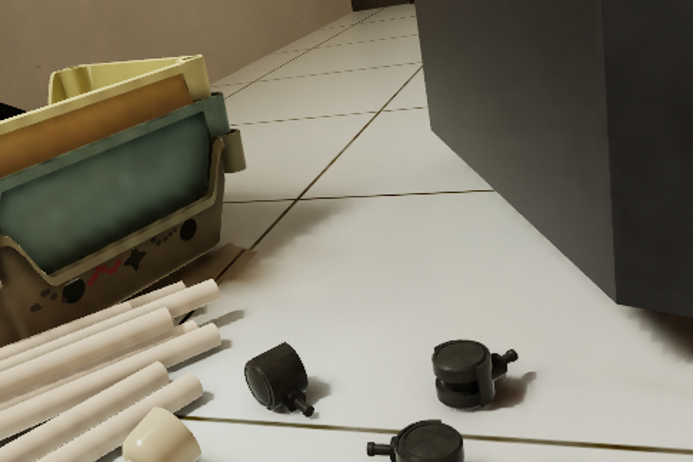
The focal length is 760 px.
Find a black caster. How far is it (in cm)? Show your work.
Location: (462, 389)
Endpoints: (434, 374), (505, 374)
Size in the image = 505 - 434 = 71 px
True size ~ 4.6 cm
Depth = focal length * true size / size in the image = 760 * 4.6 / 71 = 49.2 cm
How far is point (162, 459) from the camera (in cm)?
43.5
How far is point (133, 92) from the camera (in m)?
0.699
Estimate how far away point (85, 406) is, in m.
0.525
